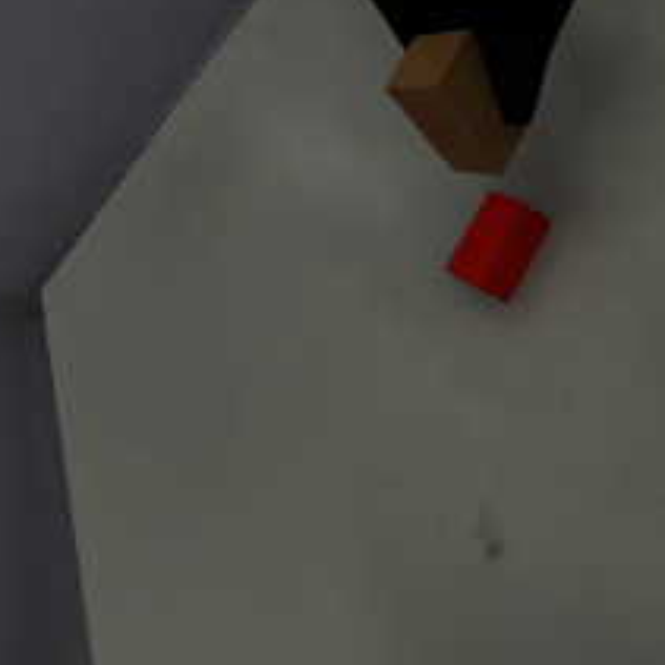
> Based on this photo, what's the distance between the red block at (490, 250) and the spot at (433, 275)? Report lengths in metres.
0.059 meters
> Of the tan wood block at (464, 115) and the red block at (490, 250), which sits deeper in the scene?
the red block
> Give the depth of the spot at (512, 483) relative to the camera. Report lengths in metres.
0.268 meters
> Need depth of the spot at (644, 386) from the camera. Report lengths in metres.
0.233 meters
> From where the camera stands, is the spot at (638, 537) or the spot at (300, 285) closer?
the spot at (638, 537)
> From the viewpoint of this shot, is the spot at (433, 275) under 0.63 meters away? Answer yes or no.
yes
